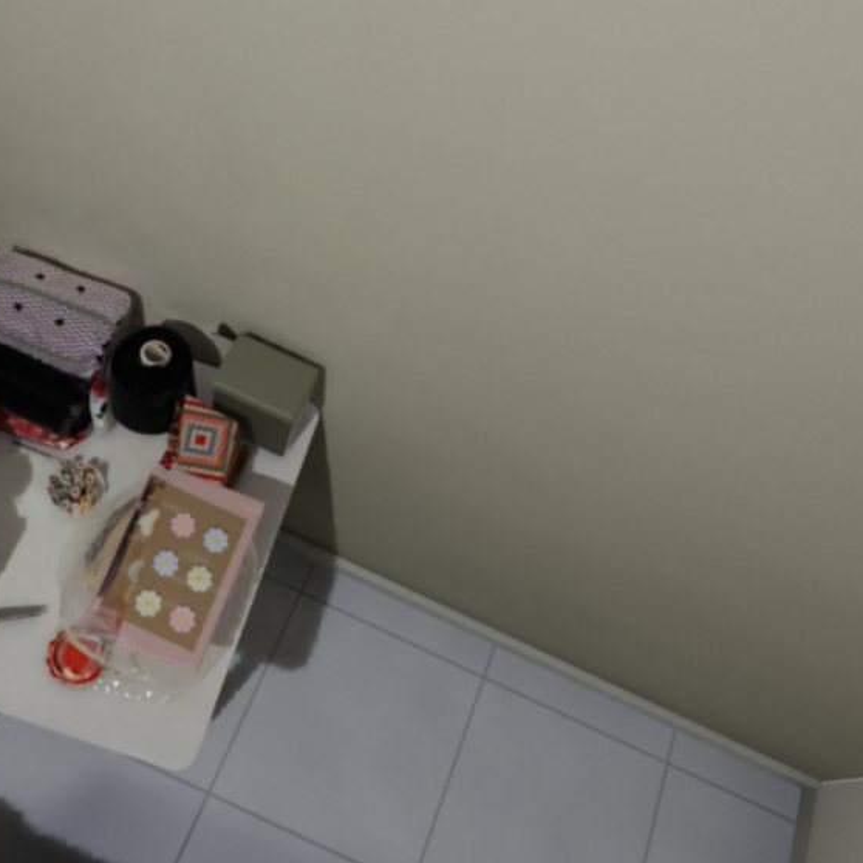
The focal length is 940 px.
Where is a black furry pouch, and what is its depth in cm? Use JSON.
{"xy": [42, 392], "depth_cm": 137.6}
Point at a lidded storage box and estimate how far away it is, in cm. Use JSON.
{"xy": [280, 393], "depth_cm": 138.4}
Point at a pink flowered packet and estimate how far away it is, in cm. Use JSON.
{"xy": [169, 545], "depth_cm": 128.6}
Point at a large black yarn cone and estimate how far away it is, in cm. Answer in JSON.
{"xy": [135, 375], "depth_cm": 135.7}
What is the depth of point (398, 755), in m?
2.058
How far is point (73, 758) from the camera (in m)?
1.934
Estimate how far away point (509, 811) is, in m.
2.053
